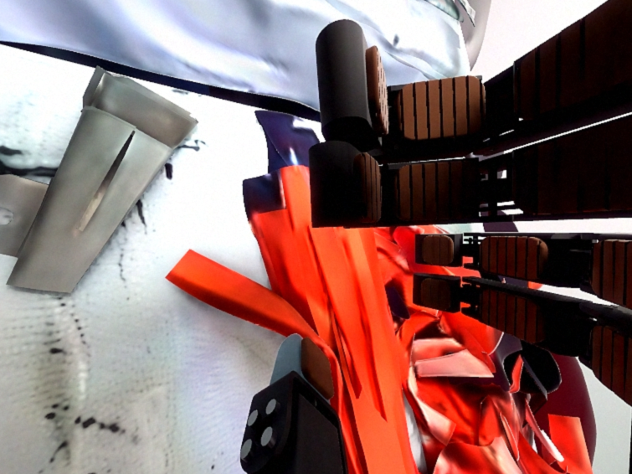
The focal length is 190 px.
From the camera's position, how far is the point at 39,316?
0.339 ft

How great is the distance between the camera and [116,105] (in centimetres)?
12.5

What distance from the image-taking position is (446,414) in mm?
216

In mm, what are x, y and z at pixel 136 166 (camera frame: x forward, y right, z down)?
(123, -113, -45)

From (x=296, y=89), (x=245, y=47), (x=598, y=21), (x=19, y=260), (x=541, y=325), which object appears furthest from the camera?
(x=296, y=89)

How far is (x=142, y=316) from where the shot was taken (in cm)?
12.3

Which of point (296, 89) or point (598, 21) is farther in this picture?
point (296, 89)

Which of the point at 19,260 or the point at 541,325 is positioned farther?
the point at 19,260

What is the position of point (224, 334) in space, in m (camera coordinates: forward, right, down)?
(0.144, -0.067, 0.072)

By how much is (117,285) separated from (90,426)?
0.075m

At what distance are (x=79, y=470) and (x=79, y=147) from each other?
0.570ft

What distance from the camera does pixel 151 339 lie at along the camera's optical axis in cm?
12.4

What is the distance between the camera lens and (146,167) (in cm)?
12.5

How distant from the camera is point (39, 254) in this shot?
0.102 metres

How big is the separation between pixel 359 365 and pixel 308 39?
0.343 metres

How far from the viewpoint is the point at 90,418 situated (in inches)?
4.22

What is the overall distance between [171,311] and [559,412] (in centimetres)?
125.3

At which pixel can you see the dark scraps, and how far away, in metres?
(281, 146), 0.182 metres

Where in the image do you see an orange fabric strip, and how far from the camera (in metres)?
[387,442], 0.164 metres
